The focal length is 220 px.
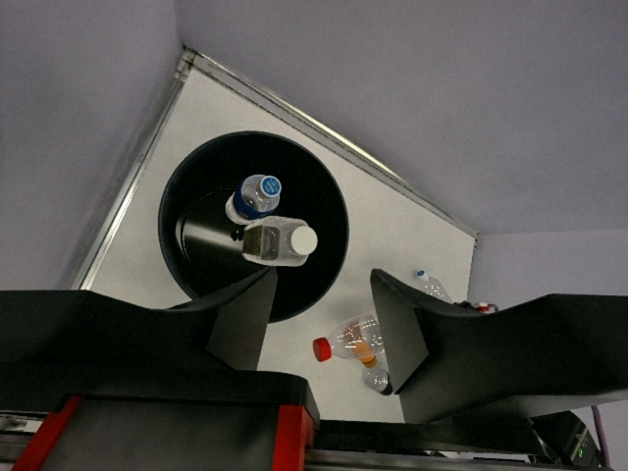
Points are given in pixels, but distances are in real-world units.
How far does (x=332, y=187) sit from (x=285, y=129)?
0.324 metres

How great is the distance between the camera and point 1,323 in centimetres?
3.5

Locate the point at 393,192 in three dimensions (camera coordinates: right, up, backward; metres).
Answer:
(0.259, 0.138, -0.720)

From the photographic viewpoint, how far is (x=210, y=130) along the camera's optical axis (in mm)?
473

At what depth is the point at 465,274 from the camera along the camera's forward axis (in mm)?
885

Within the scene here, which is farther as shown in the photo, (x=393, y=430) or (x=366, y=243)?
(x=366, y=243)

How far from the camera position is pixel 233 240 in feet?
1.552

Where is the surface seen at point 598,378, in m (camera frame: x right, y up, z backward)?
(0.036, -0.018, -0.028)

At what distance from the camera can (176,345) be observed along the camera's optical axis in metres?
0.060

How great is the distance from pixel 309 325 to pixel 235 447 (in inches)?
22.54

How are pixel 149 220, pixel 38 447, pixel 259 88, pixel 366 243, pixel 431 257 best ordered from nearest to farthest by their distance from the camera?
pixel 38 447 < pixel 149 220 < pixel 259 88 < pixel 366 243 < pixel 431 257

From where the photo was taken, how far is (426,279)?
0.706 meters

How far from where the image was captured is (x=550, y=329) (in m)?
0.033

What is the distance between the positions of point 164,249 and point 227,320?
16.3cm

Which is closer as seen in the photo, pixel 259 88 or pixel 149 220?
pixel 149 220

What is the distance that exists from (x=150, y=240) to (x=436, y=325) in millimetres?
489

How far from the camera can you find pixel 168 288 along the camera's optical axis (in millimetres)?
426
